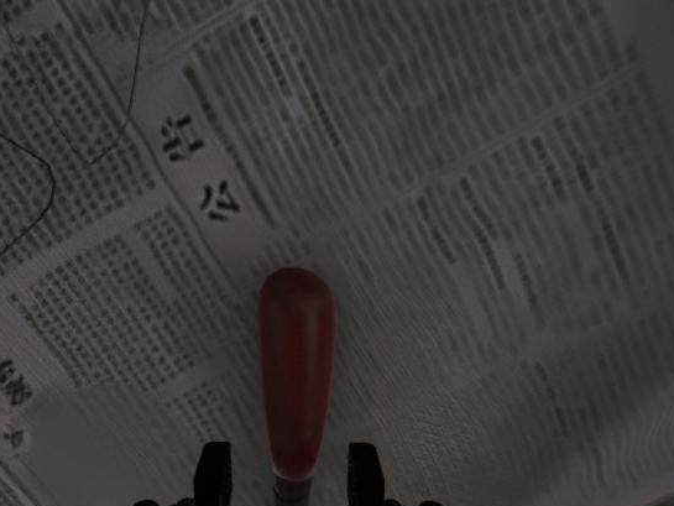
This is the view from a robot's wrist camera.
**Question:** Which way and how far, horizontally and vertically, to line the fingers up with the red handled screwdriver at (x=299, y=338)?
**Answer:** 0.3 cm right, 4.2 cm up

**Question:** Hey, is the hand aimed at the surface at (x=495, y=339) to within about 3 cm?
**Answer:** no

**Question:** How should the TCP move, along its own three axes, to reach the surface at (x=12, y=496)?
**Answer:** 11.3 cm left, 3.9 cm down, 3.6 cm forward

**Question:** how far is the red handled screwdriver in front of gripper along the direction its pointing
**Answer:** around 0.6 cm

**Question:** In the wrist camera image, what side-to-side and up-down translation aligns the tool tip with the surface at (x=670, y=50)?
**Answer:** 10.4 cm right, 12.1 cm up

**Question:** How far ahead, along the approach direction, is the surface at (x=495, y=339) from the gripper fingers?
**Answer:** around 3.0 cm

